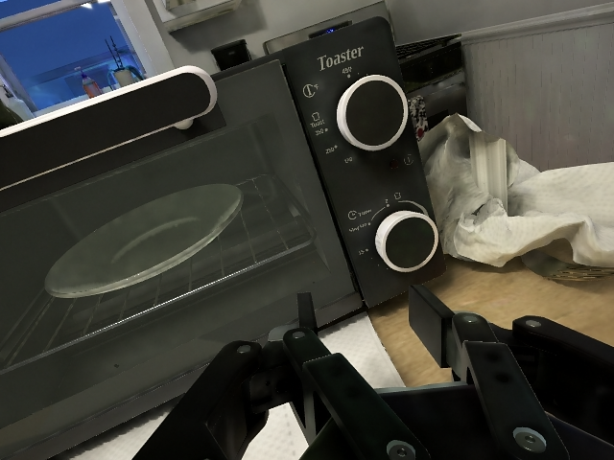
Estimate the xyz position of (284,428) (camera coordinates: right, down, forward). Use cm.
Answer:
(-1.4, 12.5, 21.0)

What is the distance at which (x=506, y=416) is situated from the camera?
7.0 cm

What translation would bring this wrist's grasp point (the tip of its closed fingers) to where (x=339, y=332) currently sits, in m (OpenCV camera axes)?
(-0.001, 0.043, 0.099)

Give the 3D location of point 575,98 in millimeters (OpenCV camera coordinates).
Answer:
(997, -490, 1242)

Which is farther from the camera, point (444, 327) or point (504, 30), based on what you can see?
point (504, 30)

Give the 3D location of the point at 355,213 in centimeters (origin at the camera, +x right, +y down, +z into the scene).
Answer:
(3.4, -1.2, 23.2)

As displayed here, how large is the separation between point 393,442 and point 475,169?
256mm

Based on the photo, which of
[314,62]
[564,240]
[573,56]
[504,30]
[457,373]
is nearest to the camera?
[457,373]

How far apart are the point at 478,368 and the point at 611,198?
0.264 m

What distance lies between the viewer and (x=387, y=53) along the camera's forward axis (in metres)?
0.206

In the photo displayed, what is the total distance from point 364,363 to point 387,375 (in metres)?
0.018

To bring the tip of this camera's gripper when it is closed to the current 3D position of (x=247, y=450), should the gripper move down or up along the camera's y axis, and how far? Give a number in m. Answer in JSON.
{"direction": "down", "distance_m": 0.097}

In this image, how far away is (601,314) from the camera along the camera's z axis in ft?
0.712

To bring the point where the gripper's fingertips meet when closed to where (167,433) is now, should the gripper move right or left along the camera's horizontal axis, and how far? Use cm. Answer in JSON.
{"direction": "left", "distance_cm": 5.8}

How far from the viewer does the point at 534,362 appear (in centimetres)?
11.0

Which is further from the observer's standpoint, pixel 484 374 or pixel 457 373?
pixel 457 373

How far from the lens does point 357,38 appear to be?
200mm

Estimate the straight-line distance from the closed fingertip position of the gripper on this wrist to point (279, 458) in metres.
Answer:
0.108

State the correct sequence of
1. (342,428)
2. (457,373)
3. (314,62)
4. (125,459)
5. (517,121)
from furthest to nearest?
(517,121) > (125,459) > (314,62) > (457,373) > (342,428)

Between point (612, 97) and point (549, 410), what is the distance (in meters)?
1.487

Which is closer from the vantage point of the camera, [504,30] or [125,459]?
[125,459]

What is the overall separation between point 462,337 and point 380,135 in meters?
0.132

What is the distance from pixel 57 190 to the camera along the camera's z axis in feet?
0.587

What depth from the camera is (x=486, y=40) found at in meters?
1.486

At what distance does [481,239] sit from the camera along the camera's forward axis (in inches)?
10.13

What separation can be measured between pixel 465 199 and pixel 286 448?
0.763 ft

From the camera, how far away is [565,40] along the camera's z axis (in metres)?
1.192
